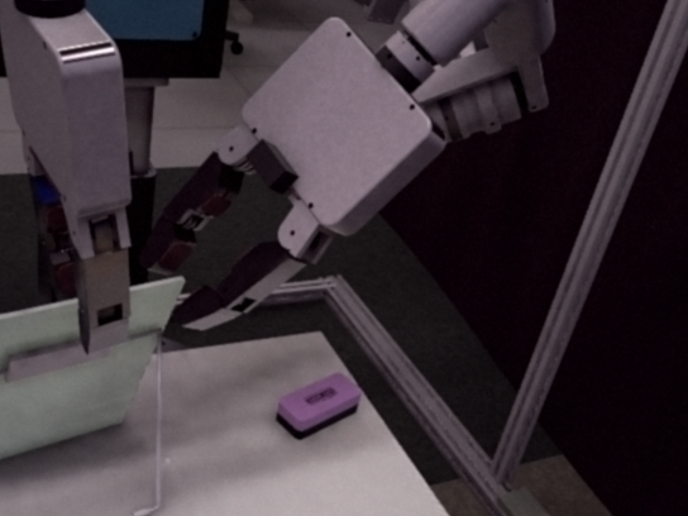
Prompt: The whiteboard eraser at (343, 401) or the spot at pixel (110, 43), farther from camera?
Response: the whiteboard eraser at (343, 401)

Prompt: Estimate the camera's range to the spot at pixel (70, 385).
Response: about 90.0 cm

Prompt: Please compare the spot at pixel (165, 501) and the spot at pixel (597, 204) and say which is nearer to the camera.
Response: the spot at pixel (165, 501)

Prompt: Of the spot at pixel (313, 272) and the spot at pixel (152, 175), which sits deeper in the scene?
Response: the spot at pixel (313, 272)

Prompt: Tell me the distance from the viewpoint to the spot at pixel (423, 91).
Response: about 101.0 cm

